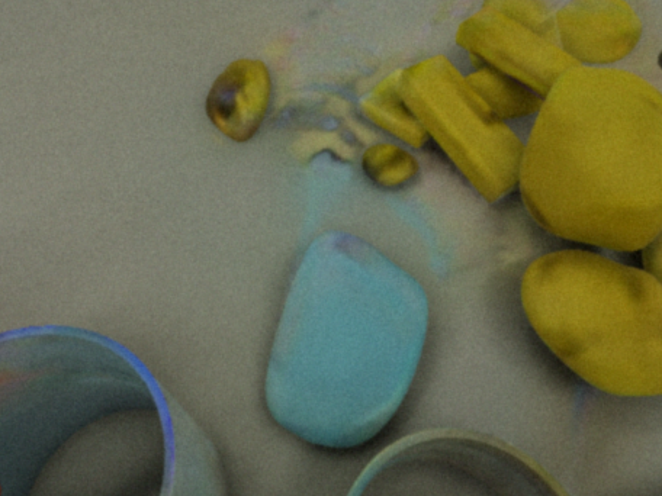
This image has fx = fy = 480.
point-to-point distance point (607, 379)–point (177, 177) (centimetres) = 26.9
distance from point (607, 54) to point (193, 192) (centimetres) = 34.0
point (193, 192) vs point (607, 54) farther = point (607, 54)
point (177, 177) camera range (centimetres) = 31.6
